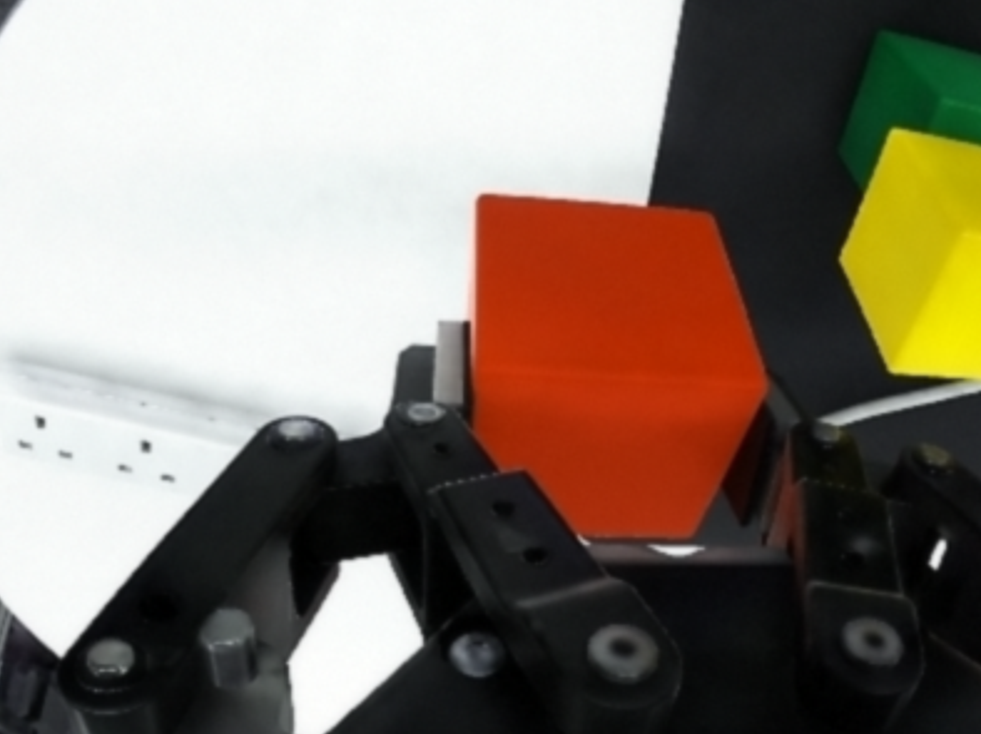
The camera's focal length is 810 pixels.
To line the hand up with the green cube at 929,75, how far left or right, and how far up or down? [centimeters] A rough figure will do.
=> 11 cm right and 6 cm up.
To line the hand up with the yellow cube at 972,262, how far left or right, and how far up or down? [centimeters] A rough figure will do.
=> 10 cm right and 2 cm up.
To line the hand up with the white power strip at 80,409, how far left or right, and how far up or down? [centimeters] A rough figure will do.
=> 20 cm left and 9 cm down.
how far do I still have to push forward to be even with the white power strip
[centimeters] A rough figure will do.
=> Around 15 cm.
How deep is the green cube at 929,75 relative to the fingertips, in the gripper's pointing direction? [centimeters] A rough figure will do.
=> Around 7 cm.
